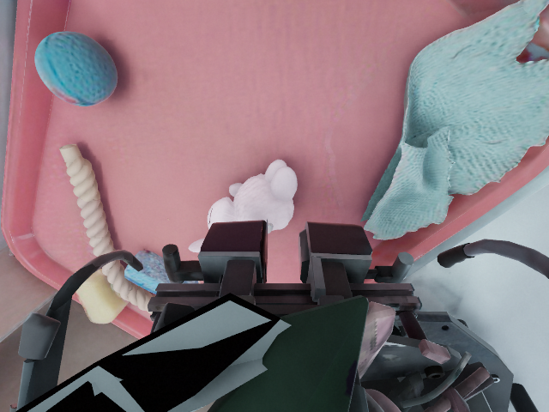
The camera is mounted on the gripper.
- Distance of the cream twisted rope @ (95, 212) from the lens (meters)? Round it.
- 0.23 meters.
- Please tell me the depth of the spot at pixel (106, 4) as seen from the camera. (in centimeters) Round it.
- 16 centimeters.
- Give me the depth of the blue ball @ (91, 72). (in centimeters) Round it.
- 15 centimeters.
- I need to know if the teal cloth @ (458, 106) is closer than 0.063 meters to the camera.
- Nope.
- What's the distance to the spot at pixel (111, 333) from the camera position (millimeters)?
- 336 millimeters.
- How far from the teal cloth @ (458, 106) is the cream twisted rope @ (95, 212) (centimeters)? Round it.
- 28 centimeters.
